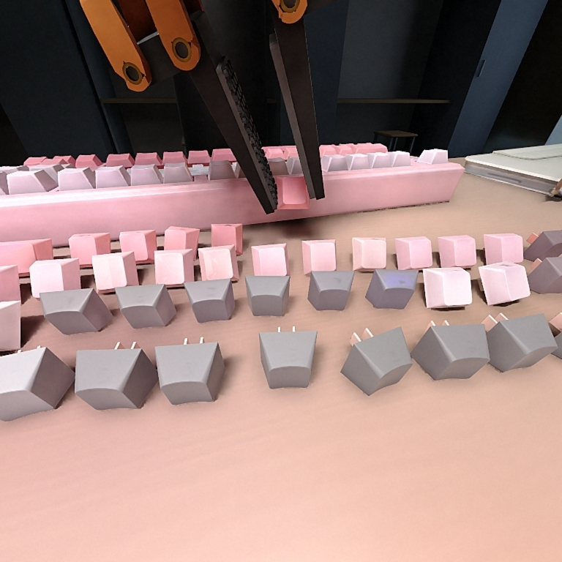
### Which is farther out, the spot at (x=3, y=501) or the spot at (x=234, y=178)? Reply in plain English.
The spot at (x=234, y=178) is further away.

### So which is further, the spot at (x=170, y=157) or the spot at (x=142, y=391)? Reply in plain English.
Looks like the spot at (x=170, y=157).

### Seen from the camera, which is farther off, the spot at (x=204, y=244) or the keycap at (x=434, y=355)? Reply in plain English.
That would be the spot at (x=204, y=244).

### how far between the keycap at (x=434, y=355) and the spot at (x=204, y=244)
Reply in plain English.
That's roughly 5.3 inches.

### What's the as-the-crow-flies distance from the spot at (x=170, y=157) to the spot at (x=142, y=391)? Reply in plain English.
Roughly 9.0 inches in a straight line.

